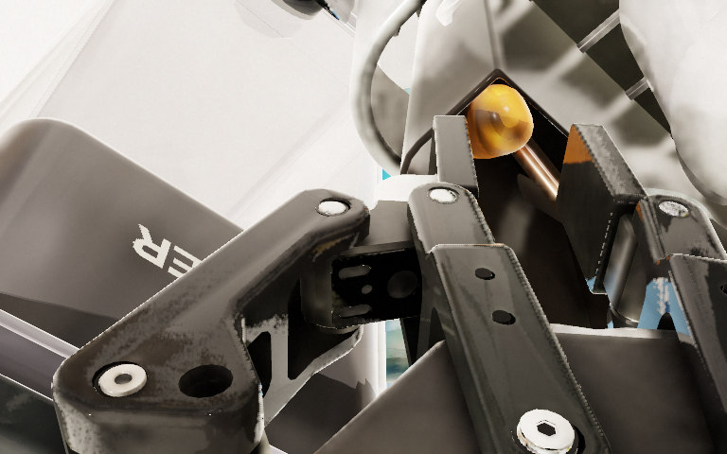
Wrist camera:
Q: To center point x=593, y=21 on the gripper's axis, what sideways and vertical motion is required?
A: 6.2 cm right; 1.4 cm down
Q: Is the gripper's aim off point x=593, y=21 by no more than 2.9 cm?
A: no
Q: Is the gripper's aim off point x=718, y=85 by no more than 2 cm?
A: no
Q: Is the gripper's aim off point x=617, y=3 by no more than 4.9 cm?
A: no
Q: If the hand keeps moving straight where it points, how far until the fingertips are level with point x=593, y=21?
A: 17.5 cm
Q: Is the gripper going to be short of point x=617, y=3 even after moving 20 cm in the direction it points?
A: no
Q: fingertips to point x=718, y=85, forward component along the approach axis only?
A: 3.0 cm
